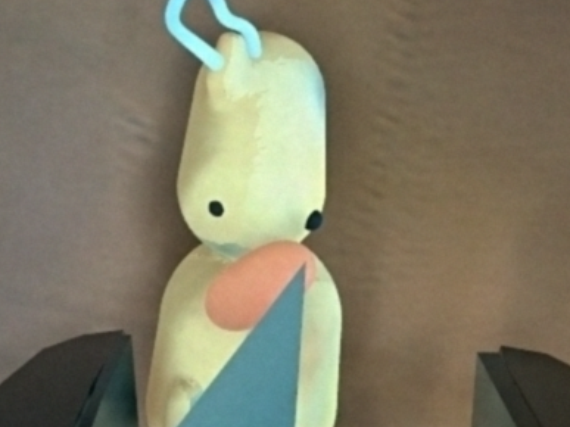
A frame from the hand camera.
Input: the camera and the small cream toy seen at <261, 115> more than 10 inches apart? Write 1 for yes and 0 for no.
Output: 0
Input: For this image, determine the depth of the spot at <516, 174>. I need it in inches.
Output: 5 inches
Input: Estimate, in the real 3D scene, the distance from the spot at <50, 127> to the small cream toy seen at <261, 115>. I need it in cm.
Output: 4 centimeters
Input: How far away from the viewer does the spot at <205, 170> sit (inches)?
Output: 4 inches
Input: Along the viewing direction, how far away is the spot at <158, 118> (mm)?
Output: 125 millimeters
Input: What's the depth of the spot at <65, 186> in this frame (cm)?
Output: 13 centimeters
